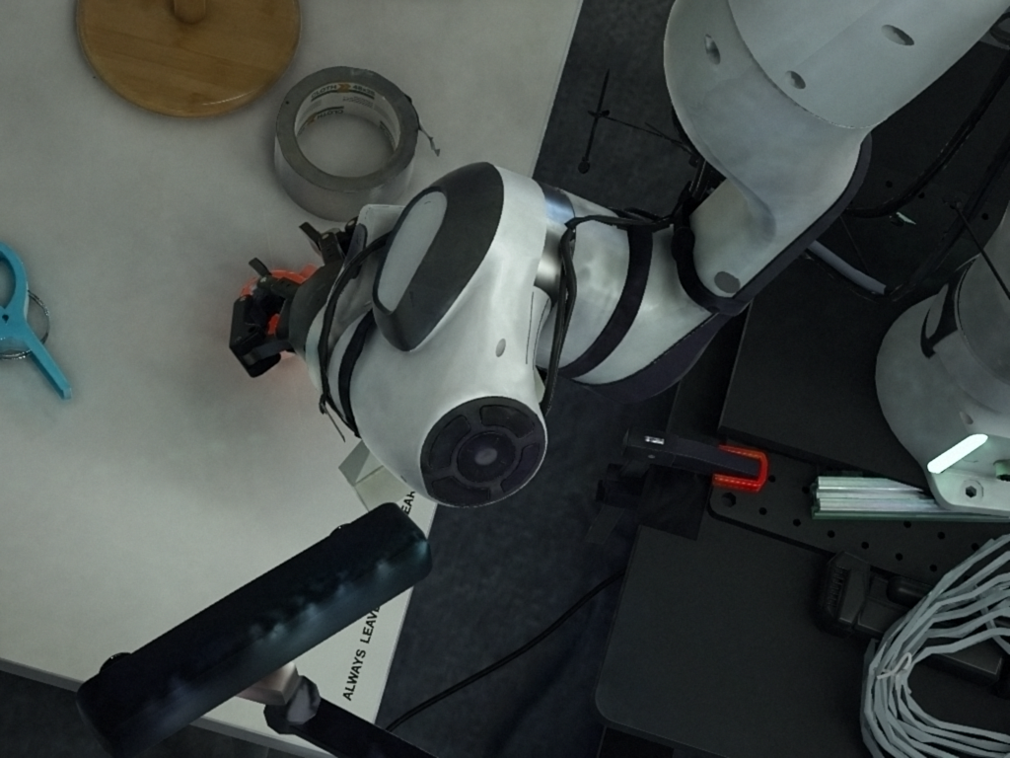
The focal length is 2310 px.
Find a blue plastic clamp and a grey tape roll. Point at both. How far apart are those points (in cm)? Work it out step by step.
Blue plastic clamp: pixel (17, 313), depth: about 160.3 cm
Grey tape roll: pixel (301, 180), depth: about 164.3 cm
Offset in the image plane: about 21.7 cm
Depth offset = 164.3 - 160.3 = 4.0 cm
Total distance = sqrt(offset in the image plane^2 + depth offset^2) = sqrt(21.7^2 + 4.0^2) = 22.1 cm
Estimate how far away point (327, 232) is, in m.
1.48
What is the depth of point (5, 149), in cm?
167.3
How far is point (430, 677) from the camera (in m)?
2.32
